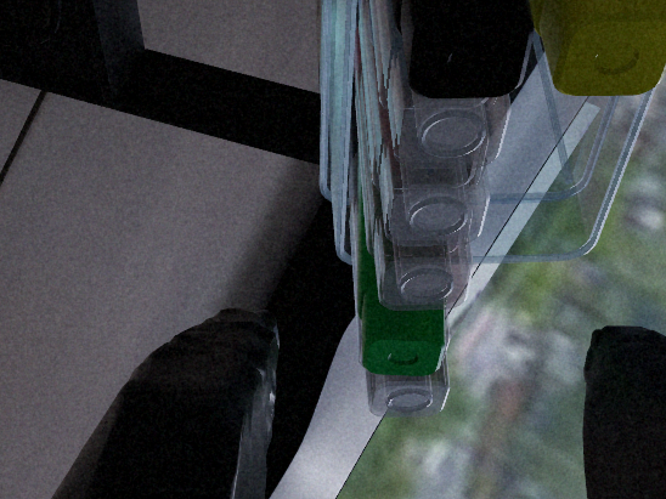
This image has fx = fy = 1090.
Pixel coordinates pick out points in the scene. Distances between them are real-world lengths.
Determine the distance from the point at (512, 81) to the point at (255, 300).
11.3 inches

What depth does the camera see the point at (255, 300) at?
14.3 inches

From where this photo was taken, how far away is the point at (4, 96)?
8.1 inches

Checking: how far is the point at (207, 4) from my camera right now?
9.7 inches

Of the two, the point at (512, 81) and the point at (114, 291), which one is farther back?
The point at (114, 291)

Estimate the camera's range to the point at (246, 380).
3.2 inches

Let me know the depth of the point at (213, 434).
2.8 inches

